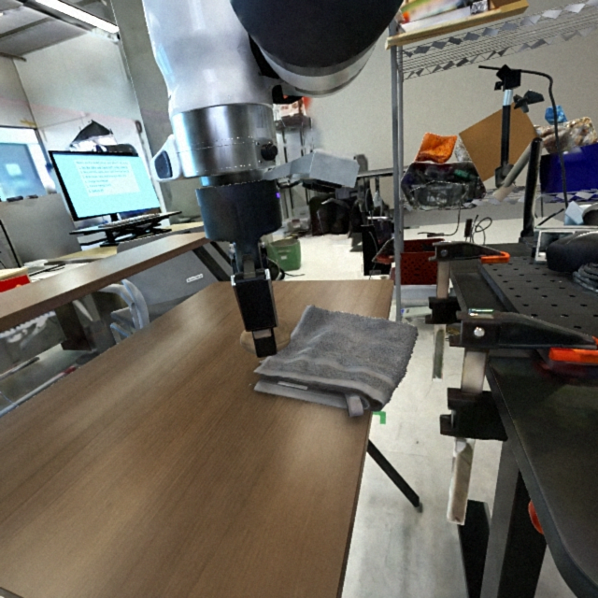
what depth is the spot at pixel 545,245 at
In mm, please. Leave out the unit. -> 464
Find out if the grey cloth @ 325,359 is farther than 190 mm from the camera -> Yes.
Need to know the nearer one: the spot at pixel 355,32 or the spot at pixel 519,571. -> spot at pixel 355,32
